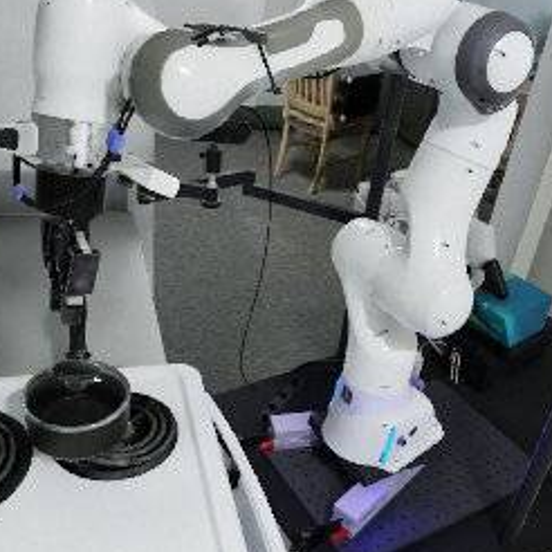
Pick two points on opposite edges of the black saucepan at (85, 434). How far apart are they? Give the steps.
Physical size ≈ 12.9 cm
Endpoints: (29, 439), (125, 431)
Size in the image = √((125 − 29)² + (439 − 431)²) = 96 px
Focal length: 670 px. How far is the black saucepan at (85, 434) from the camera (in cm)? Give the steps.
Distance from the camera = focal length × physical size ÷ size in the image = 670 × 12.9 ÷ 96 = 90.0 cm
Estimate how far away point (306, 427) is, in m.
1.221
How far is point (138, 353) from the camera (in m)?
1.168
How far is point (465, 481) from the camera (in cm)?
121.3
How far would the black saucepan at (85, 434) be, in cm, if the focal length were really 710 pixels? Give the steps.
Distance from the camera = focal length × physical size ÷ size in the image = 710 × 12.9 ÷ 96 = 95.4 cm
